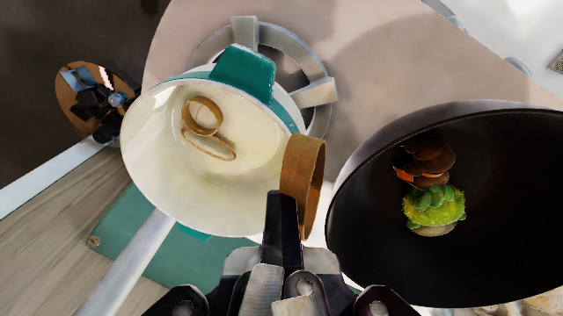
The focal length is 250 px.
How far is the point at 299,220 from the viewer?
0.11m

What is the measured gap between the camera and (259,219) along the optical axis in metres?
0.20

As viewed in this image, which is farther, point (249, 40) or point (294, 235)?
point (249, 40)

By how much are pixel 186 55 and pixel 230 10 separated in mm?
55

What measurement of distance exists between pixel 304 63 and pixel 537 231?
0.703ft

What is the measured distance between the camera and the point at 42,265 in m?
0.99

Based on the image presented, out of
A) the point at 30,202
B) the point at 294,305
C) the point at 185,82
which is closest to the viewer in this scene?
the point at 294,305

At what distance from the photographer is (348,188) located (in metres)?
0.21

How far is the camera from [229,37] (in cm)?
18.9

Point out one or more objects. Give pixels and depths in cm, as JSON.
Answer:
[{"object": "brown band", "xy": [298, 179], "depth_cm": 9.7}, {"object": "brown plush toy", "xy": [427, 158], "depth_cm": 17.3}, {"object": "green plush toy", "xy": [421, 206], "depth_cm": 19.2}]

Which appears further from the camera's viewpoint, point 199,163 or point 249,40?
point 199,163

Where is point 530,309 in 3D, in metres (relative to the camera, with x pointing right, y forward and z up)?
(0.260, 0.261, -0.158)

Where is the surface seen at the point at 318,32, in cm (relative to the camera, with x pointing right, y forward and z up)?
(2.8, 18.9, 9.5)

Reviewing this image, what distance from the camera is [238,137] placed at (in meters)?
0.21

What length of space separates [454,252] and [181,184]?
0.25 m

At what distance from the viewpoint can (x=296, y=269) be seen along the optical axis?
0.08m

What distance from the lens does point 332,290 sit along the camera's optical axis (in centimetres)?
7.5

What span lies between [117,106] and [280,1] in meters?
1.26
